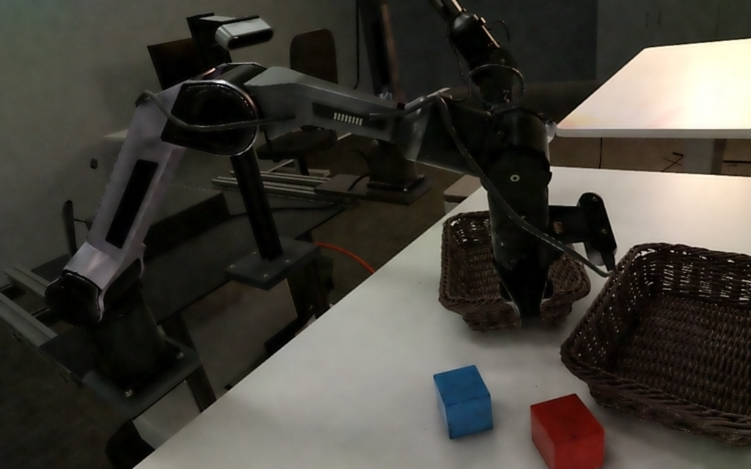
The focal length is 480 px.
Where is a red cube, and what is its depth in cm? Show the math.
Position in the image: (570, 419)
Edges: (530, 431), (605, 431)
Apparent size = 605 - 530 = 75 px
Actual size ≈ 7.3 cm
Depth = focal length * actual size / apparent size = 480 * 7.3 / 75 = 46.7 cm
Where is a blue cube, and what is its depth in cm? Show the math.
Position in the image: (465, 387)
Edges: (456, 369), (472, 434)
Apparent size = sqrt((472 - 456)^2 + (434 - 369)^2) = 67 px
Actual size ≈ 6.9 cm
Depth = focal length * actual size / apparent size = 480 * 6.9 / 67 = 49.4 cm
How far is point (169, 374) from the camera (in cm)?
59.4
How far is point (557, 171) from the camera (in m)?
1.152
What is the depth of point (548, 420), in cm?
45.7
